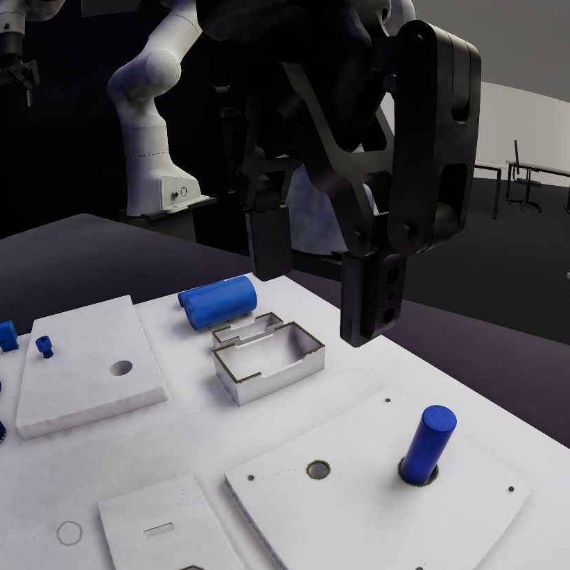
the blue rectangular plug located at x=4, y=335 depth value: 220 mm
pixel x=292, y=430 depth value: 175 mm
the large blue cylinder located at x=234, y=291 depth value: 273 mm
pixel x=314, y=42 depth value: 82 mm
pixel x=196, y=395 depth value: 201 mm
pixel x=42, y=340 depth value: 206 mm
pixel x=433, y=397 depth: 189 mm
the blue rectangular plug located at x=4, y=335–the large blue cylinder located at x=234, y=291 distance: 223 mm
